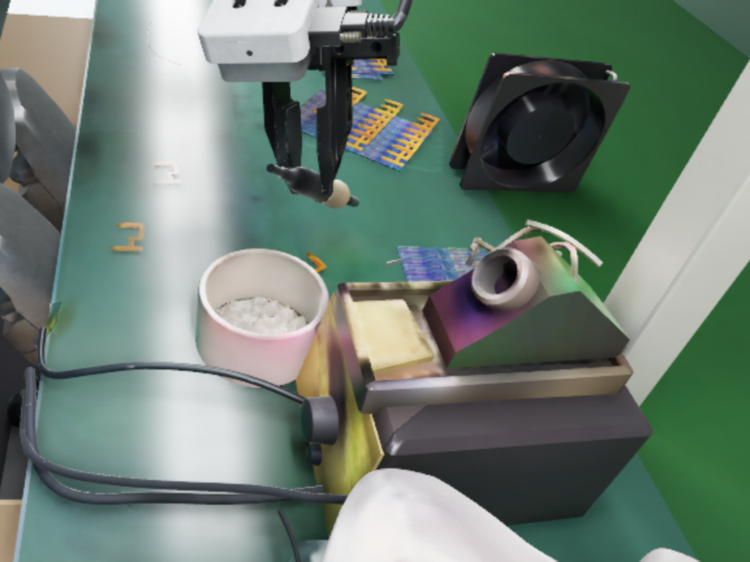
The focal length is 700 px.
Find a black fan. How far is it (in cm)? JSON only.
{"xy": [531, 107], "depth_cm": 63.3}
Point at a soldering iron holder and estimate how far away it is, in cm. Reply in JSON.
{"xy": [543, 333], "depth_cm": 35.3}
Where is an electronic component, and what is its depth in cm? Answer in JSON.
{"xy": [373, 142], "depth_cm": 71.3}
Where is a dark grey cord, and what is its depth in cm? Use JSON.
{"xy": [103, 478], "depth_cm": 37.6}
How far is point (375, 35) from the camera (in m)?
0.312
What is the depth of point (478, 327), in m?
0.351
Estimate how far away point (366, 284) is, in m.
0.393
